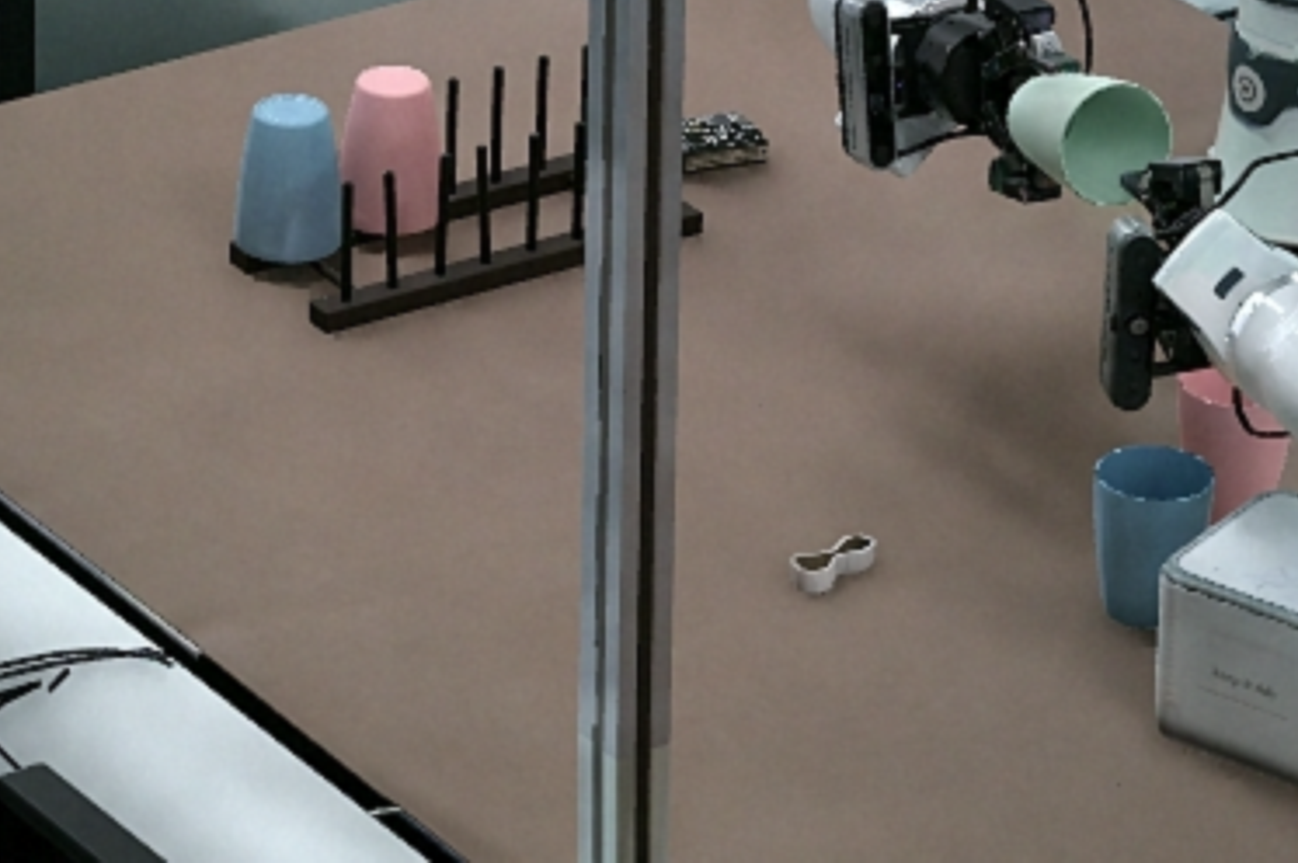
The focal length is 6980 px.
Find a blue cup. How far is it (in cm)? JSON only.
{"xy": [276, 207], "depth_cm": 496.7}
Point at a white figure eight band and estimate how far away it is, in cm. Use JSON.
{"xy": [843, 561], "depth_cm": 462.8}
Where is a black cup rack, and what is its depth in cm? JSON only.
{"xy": [527, 179], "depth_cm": 512.0}
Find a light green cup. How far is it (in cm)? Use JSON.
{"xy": [1111, 137], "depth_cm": 455.7}
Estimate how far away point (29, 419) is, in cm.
479.3
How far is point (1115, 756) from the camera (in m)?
4.430
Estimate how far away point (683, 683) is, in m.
4.496
